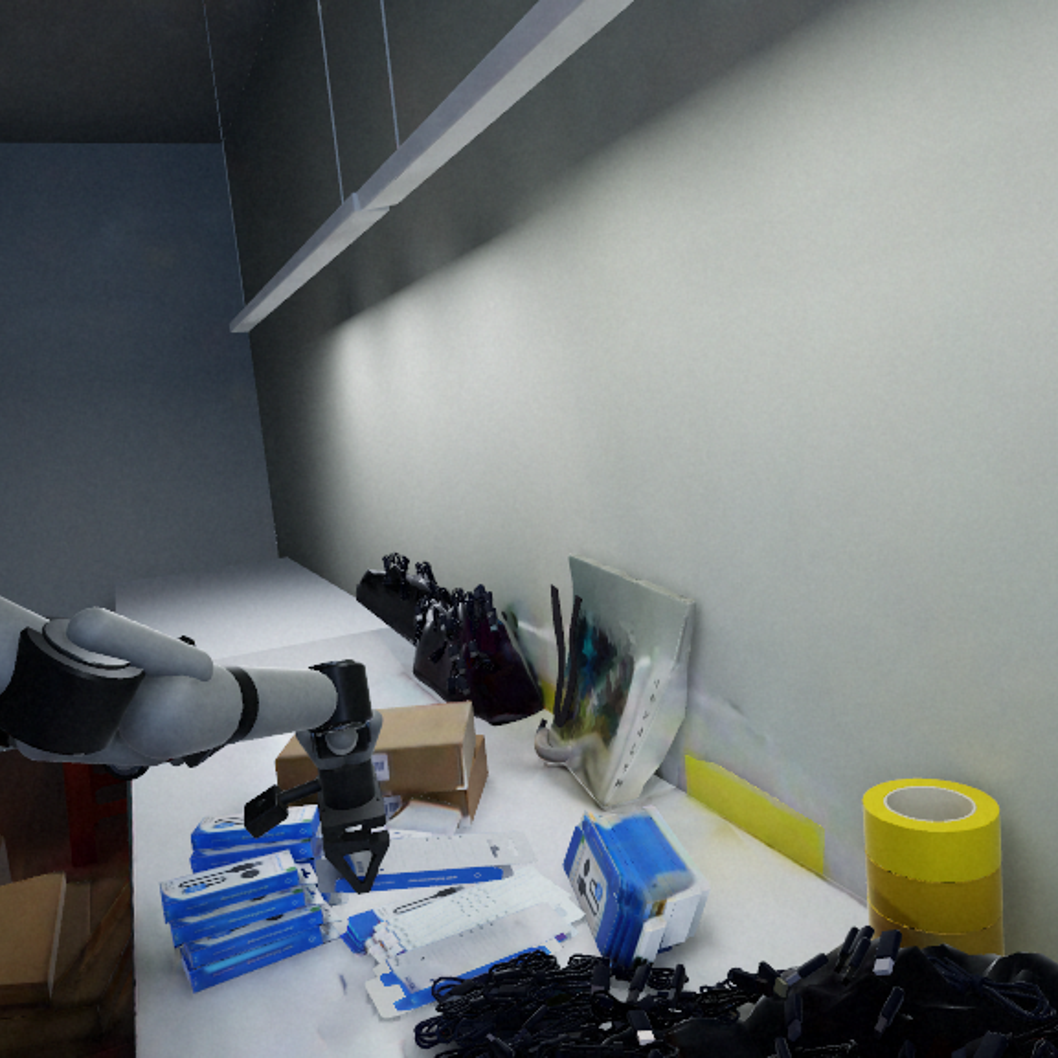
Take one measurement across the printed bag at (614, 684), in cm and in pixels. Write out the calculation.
True size ≈ 35.6 cm
Endpoints: (601, 806), (626, 573)
Size in pixels = sqrt((626 - 601)^2 + (806 - 573)^2) = 234 px
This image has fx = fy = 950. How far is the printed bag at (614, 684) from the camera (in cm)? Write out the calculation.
Distance from the camera = focal length * true size / size in pixels = 950 * 35.6 / 234 = 144.5 cm
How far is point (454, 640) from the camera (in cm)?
200.8
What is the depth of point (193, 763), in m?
1.129
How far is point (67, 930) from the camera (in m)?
1.547
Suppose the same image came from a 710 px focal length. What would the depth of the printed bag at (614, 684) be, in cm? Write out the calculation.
Distance from the camera = focal length * true size / size in pixels = 710 * 35.6 / 234 = 108.0 cm
